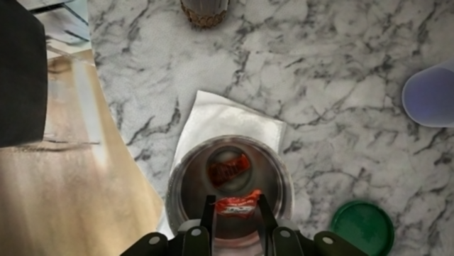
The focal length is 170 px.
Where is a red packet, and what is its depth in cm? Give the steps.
Position in the image: (218, 178)
Edge pixels: (209, 178), (248, 162)
Size in the image = √((248 - 209)² + (178 - 162)²) = 42 px
True size ≈ 5.9 cm
Distance from the camera = focal length · true size / size in the image = 170 · 5.9 / 42 = 23.9 cm
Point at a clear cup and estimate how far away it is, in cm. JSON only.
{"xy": [203, 19], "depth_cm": 24.2}
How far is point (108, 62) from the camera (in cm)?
26.4
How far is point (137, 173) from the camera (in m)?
0.994
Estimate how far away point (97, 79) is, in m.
1.024
